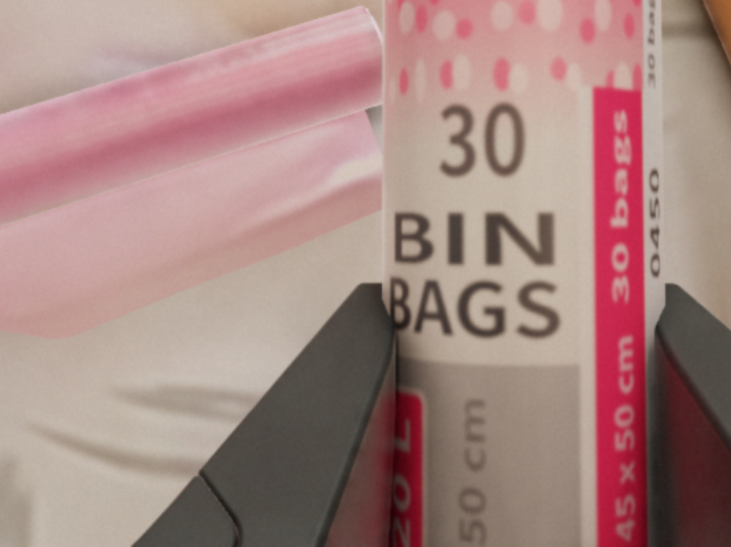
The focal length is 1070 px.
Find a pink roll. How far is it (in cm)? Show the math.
Location: (173, 179)
Opposite edges: (128, 76), (191, 286)
Size in the image = sqrt((191 - 128)^2 + (286 - 76)^2) = 219 px
Actual size: about 5.2 cm
Distance from the camera = focal length * actual size / size in the image = 1070 * 5.2 / 219 = 25.4 cm
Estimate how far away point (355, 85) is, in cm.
25.4
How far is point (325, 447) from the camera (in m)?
0.078
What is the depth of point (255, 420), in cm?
8.2
